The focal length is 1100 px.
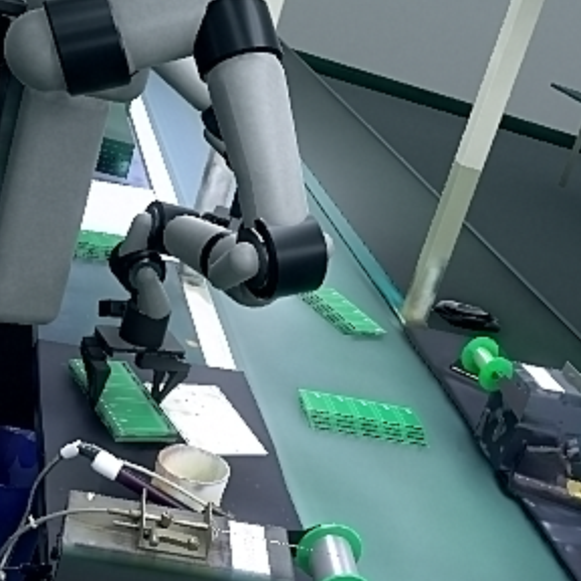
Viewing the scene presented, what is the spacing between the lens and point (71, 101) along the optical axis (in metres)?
1.23

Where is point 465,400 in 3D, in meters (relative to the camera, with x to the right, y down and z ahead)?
(0.299, 0.189, 1.868)

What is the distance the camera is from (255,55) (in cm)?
111.5

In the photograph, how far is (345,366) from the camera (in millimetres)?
1877

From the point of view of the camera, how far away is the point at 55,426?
1397 millimetres

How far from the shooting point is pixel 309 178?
10.005ft

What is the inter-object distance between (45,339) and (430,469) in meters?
0.58

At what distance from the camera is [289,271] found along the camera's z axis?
1.10 m

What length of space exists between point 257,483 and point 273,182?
0.46 m

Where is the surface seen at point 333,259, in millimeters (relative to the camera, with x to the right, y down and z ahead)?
(97, -68, 2436)

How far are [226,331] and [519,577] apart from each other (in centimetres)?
69.5

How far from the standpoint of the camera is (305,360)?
1.85m

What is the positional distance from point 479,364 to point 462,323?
64.3 cm

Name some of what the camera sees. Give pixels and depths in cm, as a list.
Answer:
- grey soldering machine (152, 561): 97.7 cm
- soldering iron stand (551, 465): 159.4 cm

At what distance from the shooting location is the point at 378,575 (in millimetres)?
1293
